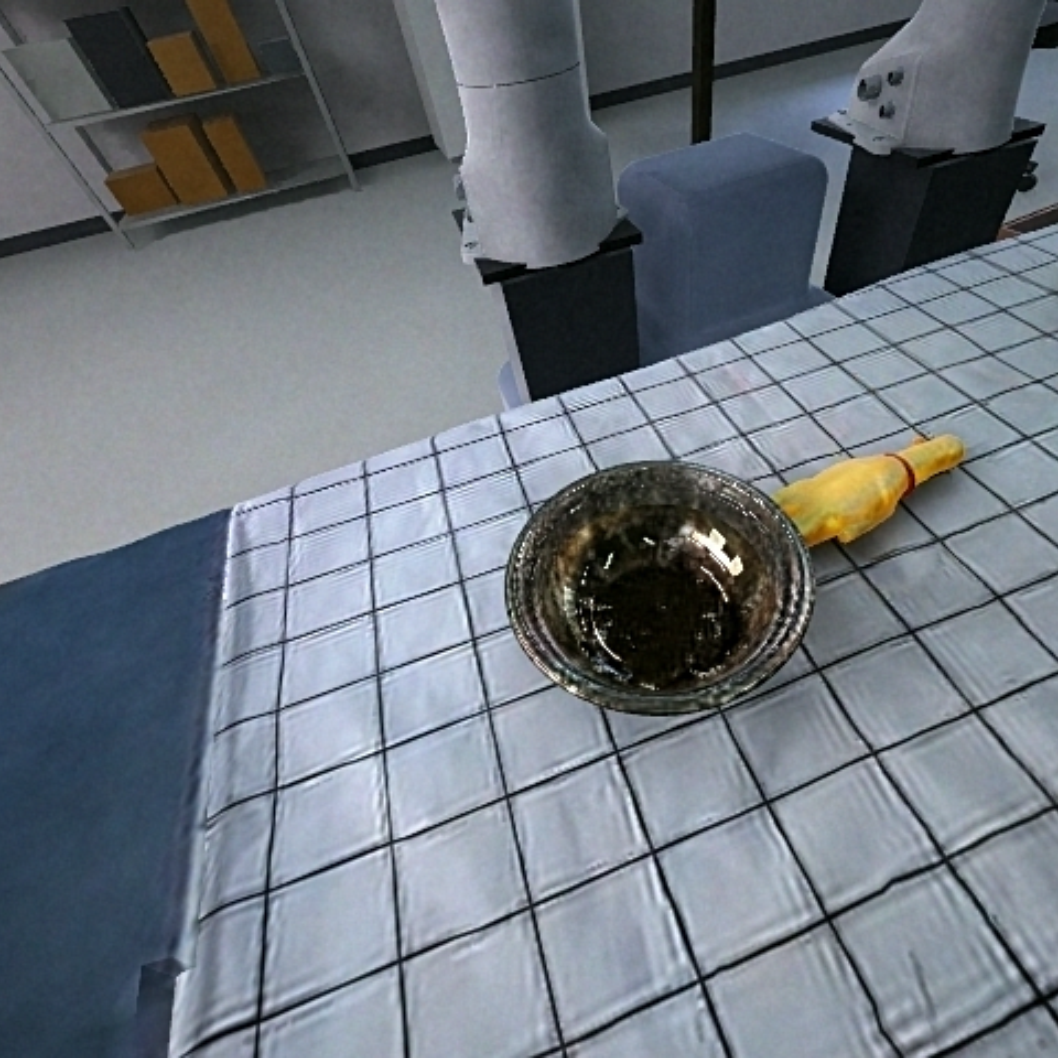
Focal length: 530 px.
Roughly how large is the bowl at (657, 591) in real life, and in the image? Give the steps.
Physical span ≈ 12.9 cm
Edges: (505, 588), (814, 588)
Span in the image = 814 - 505 = 309 px
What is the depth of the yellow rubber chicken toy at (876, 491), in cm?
26.9
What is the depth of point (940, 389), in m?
0.34
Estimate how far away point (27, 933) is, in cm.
20.0
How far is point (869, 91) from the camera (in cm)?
62.5
